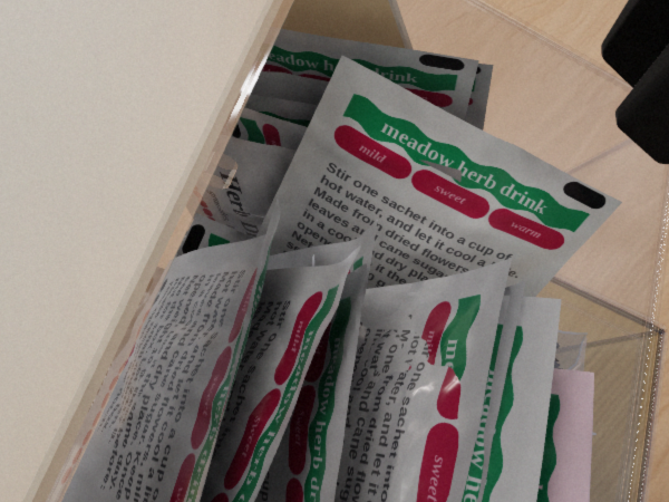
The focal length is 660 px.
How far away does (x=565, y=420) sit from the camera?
13.1 cm

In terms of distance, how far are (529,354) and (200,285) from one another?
0.07 m

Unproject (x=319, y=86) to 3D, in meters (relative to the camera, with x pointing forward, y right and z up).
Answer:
(0.159, -0.004, 0.040)

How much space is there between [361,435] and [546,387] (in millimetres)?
37

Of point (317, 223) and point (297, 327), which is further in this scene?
point (317, 223)

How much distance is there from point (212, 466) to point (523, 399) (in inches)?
2.23

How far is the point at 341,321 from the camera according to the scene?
0.395ft

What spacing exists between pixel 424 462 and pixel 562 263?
66 mm

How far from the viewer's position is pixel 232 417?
0.12m

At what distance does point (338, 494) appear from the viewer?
0.13m

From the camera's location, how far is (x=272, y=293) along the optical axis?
0.14 metres

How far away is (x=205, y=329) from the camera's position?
0.14 metres

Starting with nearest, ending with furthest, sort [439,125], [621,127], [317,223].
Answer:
1. [621,127]
2. [439,125]
3. [317,223]

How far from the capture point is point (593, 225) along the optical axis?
14.9 cm

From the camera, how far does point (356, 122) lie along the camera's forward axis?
0.14 m

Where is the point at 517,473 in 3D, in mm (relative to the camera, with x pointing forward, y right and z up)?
(109, 30, -37)

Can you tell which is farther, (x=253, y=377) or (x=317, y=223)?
(x=317, y=223)
